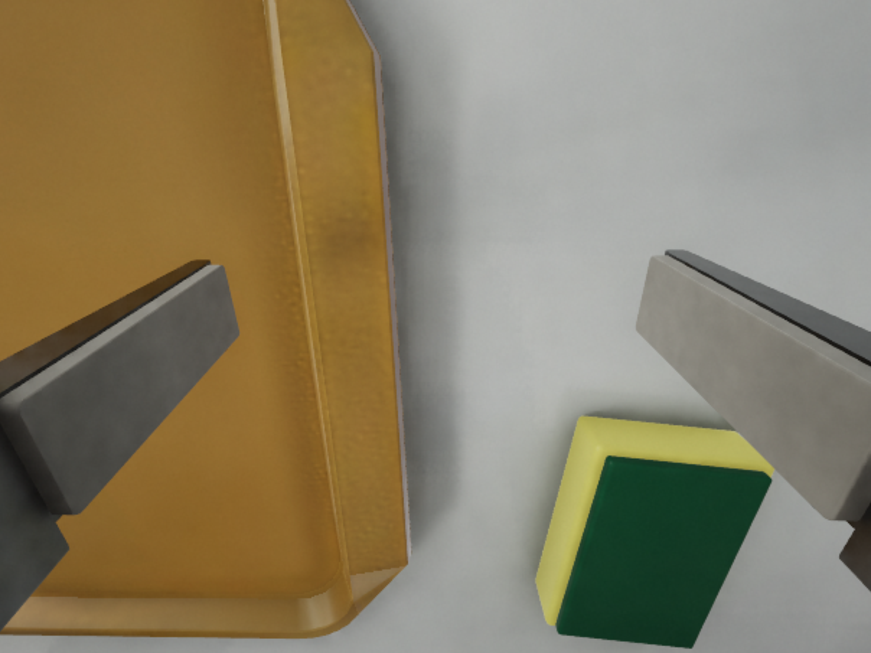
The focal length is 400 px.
[INFO] forward gripper travel left to the spot at (277, 447) (m): 0.051
[INFO] end effector move to the spot at (16, 626) (L/R, U/D, F/B) (m): left: 0.204 / down: 0.195 / forward: 0.030
[INFO] the spot at (378, 130) horizontal offset from tool tip (m): left: 0.015
[INFO] forward distance from the gripper tips along the tool axis to the spot at (378, 130) (m): 0.034
[INFO] the spot at (277, 447) side relative to gripper (left/right): left
